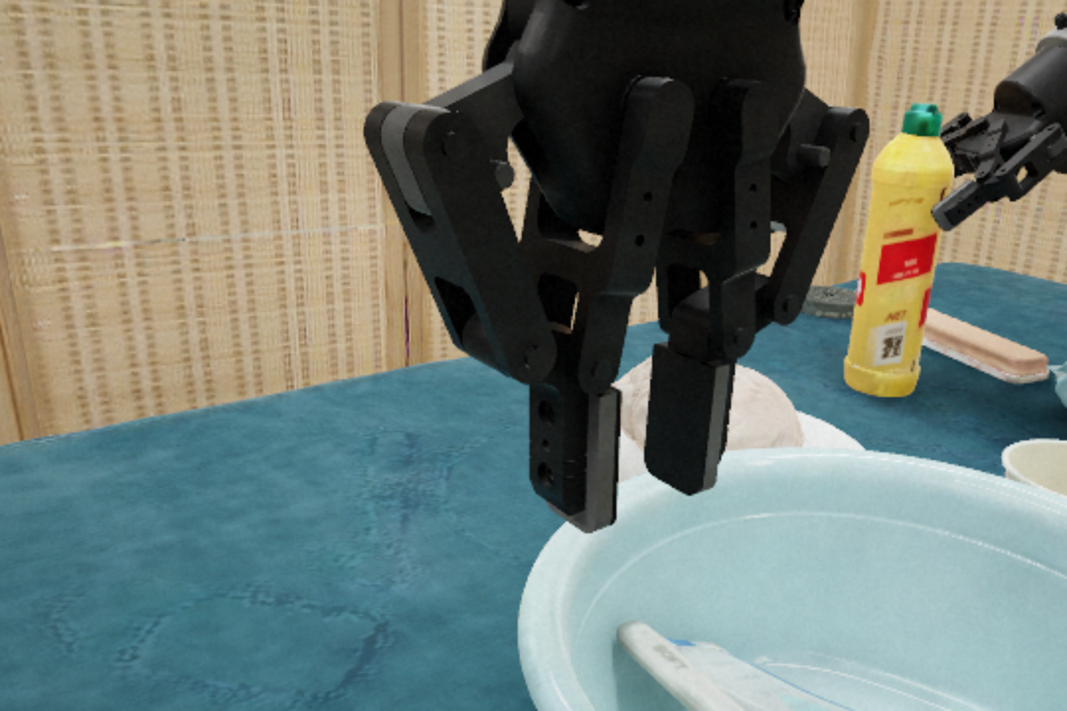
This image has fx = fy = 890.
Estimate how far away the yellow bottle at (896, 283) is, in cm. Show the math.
True size ≈ 21.1 cm
Endpoints: (880, 396), (918, 136)
Size in pixels = √((918 − 880)² + (396 − 136)²) = 263 px
Distance from the camera = focal length × true size / size in pixels = 890 × 21.1 / 263 = 71.4 cm
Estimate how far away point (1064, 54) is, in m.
0.682
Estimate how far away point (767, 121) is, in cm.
19.9
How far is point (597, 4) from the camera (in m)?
0.172
